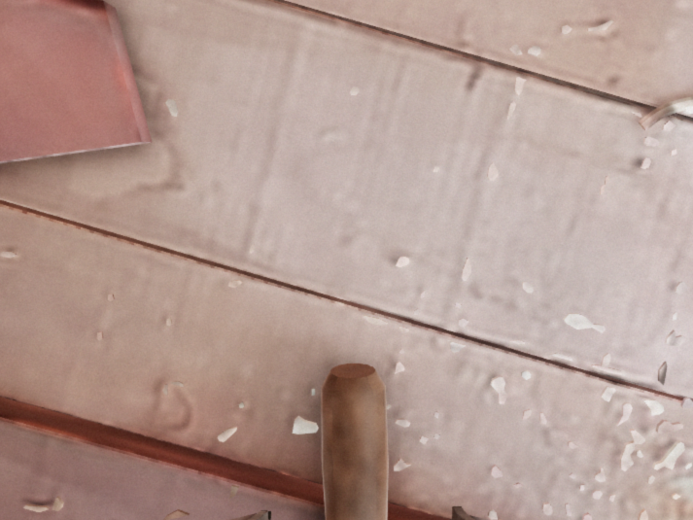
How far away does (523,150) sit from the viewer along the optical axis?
0.763ft

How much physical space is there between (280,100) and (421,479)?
136 millimetres

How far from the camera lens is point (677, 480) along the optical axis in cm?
24.8

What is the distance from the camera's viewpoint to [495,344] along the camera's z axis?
0.250 m

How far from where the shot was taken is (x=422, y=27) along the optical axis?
0.747ft

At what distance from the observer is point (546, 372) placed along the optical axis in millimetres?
244

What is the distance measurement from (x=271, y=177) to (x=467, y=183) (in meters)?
0.064

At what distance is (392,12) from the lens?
227 mm

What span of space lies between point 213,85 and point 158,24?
26mm

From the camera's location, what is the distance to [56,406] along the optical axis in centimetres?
24.9

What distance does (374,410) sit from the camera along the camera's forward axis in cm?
21.8

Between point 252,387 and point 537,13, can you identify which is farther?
point 252,387

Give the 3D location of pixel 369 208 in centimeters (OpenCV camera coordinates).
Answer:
(0.8, -1.7, 23.6)

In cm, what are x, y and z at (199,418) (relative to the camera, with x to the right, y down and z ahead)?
(-5.0, 5.4, 24.8)

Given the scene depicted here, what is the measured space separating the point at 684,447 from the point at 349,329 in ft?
0.394
